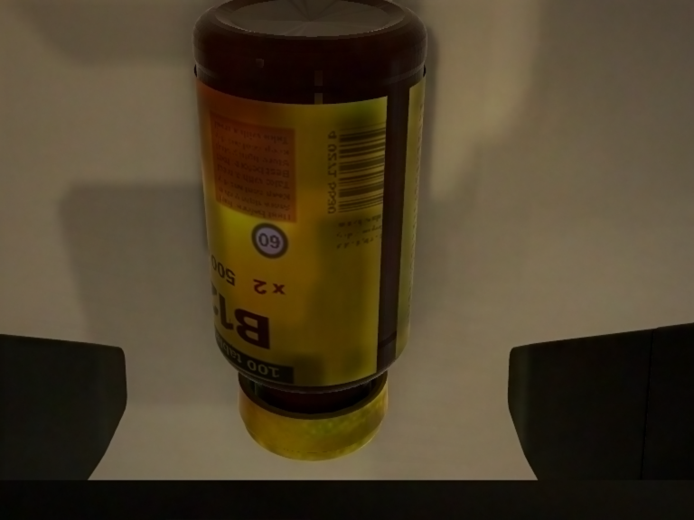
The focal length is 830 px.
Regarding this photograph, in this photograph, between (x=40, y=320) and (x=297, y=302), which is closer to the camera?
(x=297, y=302)

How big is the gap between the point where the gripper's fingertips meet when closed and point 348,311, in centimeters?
4.3

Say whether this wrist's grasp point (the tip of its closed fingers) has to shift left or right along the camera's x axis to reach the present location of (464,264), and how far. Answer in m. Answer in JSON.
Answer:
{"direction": "right", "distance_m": 0.038}

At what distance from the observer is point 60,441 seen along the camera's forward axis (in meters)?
0.114

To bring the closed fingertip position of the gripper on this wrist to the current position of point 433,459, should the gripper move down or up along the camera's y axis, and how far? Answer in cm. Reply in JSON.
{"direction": "down", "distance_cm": 4.6}

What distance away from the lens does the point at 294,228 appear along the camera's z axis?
171 mm

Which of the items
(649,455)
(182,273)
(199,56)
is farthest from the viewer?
(182,273)

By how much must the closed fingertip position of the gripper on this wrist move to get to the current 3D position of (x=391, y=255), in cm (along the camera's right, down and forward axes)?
(1.5, -2.0, 4.3)

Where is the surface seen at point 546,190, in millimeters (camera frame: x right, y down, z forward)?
(53, -18, 221)

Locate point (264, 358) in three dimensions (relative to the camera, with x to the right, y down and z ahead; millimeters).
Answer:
(-19, 23, 190)

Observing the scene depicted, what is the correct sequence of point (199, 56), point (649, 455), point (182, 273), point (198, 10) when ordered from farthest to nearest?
1. point (182, 273)
2. point (198, 10)
3. point (199, 56)
4. point (649, 455)

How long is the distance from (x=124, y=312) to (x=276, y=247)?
85 millimetres

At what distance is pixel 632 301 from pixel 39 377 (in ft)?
0.588

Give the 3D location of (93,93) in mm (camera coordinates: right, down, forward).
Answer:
(-64, -42, 207)

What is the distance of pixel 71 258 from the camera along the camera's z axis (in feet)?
0.759

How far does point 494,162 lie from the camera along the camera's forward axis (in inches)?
8.54

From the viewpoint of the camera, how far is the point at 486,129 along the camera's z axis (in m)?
0.212

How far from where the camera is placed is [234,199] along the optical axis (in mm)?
173

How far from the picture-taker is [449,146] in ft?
0.704

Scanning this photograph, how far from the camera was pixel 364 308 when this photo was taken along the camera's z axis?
7.26 inches

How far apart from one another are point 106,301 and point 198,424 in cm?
5.1

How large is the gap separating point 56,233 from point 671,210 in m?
0.168

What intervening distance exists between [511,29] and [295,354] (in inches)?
3.68

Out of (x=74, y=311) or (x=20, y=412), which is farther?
(x=74, y=311)

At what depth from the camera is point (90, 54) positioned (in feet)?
0.665

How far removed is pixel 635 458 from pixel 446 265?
0.142 m

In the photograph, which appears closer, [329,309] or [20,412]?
[20,412]
